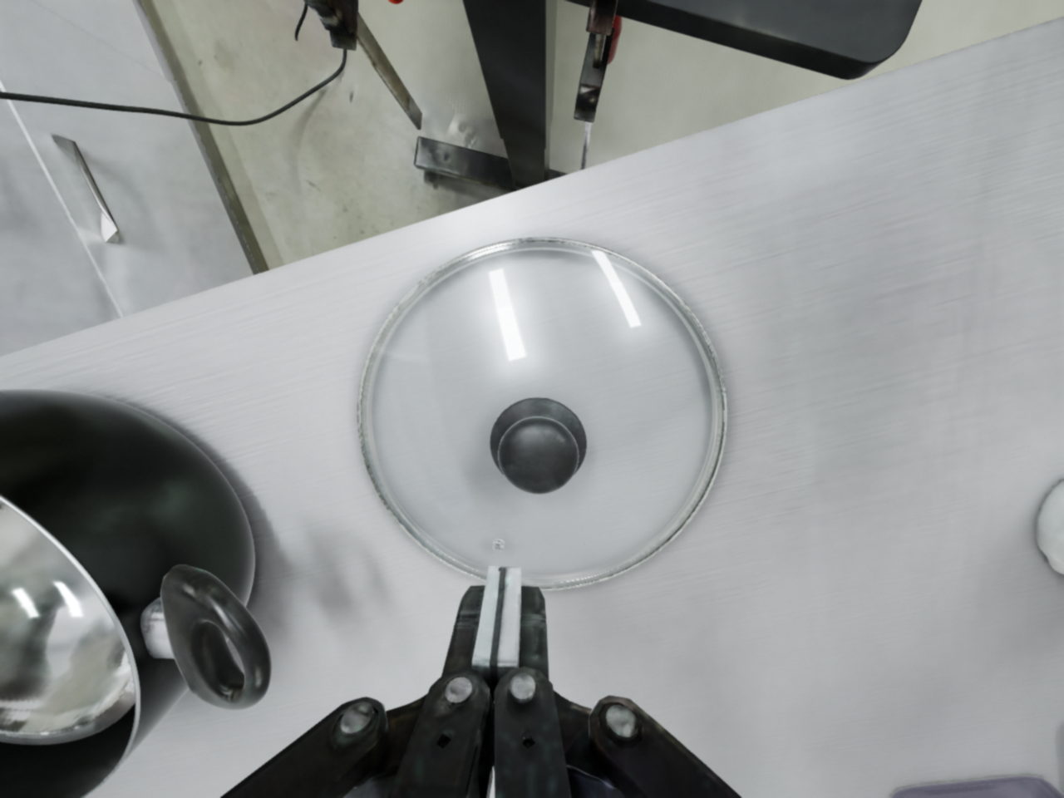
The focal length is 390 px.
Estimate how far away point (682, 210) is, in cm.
23.5
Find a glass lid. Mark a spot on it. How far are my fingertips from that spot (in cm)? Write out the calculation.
Where the fingertips would meet: pixel (506, 591), depth ≈ 12.4 cm
Glass lid: pixel (559, 352), depth ≈ 23.1 cm
Ahead = object depth - fingertip depth = 23.1 - 12.4 = 10.7 cm
Right of the fingertips ≈ 2.4 cm
Down from the fingertips ≈ -8.9 cm
Total distance = √(ahead² + right² + down²) = √(10.7² + 2.4² + (-8.9)²) = 14.1 cm
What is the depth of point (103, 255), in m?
0.681
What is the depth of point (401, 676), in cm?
32.8
